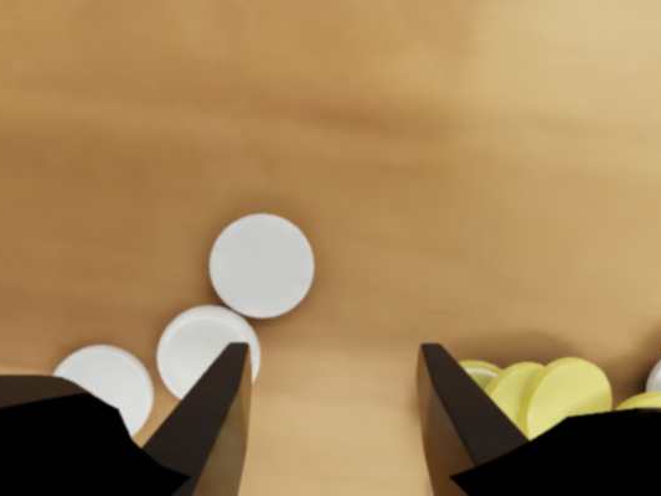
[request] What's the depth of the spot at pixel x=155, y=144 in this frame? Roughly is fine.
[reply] About 17 cm
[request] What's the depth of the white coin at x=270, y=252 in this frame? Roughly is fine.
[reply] About 17 cm
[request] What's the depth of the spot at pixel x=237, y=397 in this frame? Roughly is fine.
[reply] About 11 cm
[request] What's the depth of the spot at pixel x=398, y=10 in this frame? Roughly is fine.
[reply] About 17 cm
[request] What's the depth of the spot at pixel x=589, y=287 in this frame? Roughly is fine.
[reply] About 18 cm
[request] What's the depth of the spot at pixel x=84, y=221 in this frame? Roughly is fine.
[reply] About 17 cm
